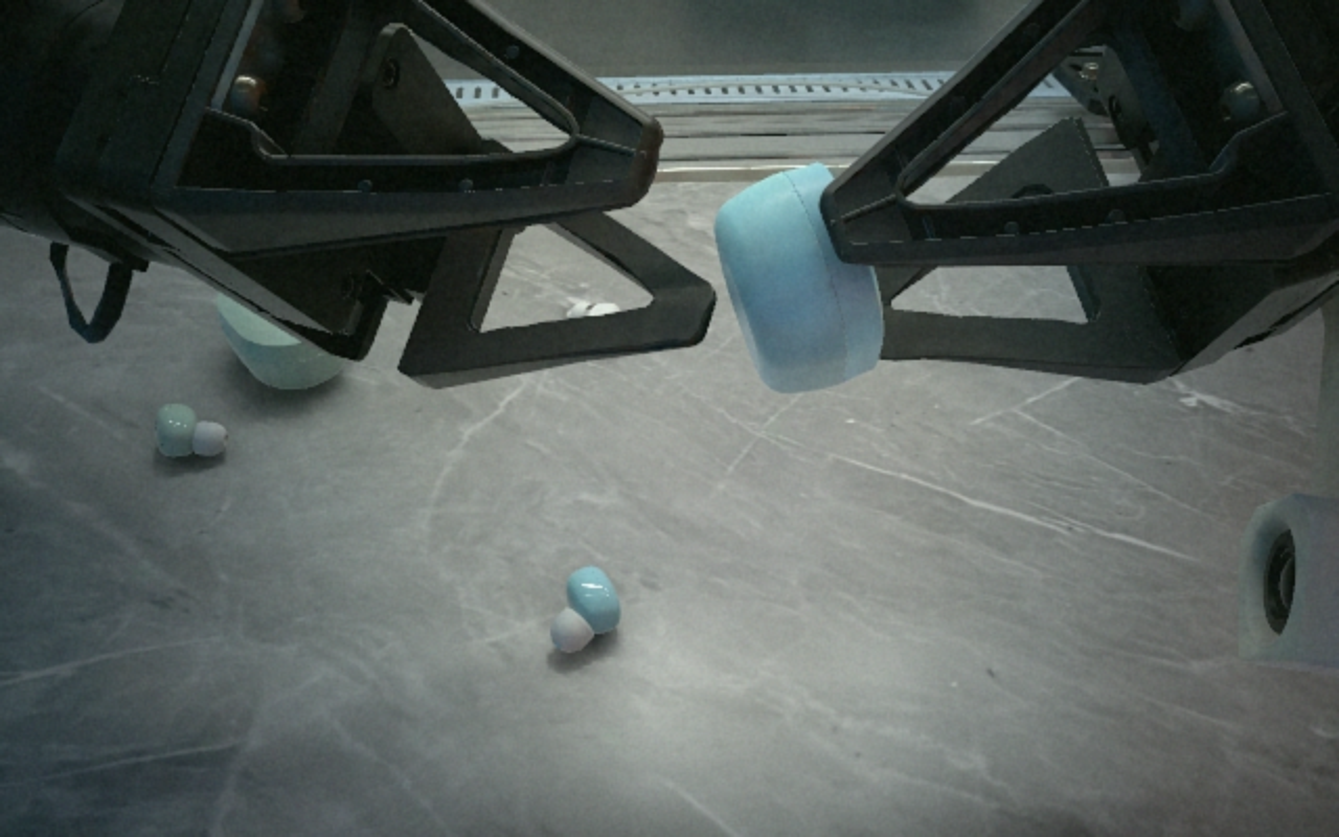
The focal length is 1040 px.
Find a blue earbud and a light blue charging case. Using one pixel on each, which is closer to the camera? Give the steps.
Blue earbud: at (593, 614), depth ≈ 30.5 cm
Light blue charging case: at (800, 293), depth ≈ 19.5 cm
Depths: 19.5 < 30.5
Answer: light blue charging case
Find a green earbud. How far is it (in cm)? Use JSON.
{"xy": [170, 440], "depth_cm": 36.1}
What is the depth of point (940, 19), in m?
0.766
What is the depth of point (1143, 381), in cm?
25.2
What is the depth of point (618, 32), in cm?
73.1
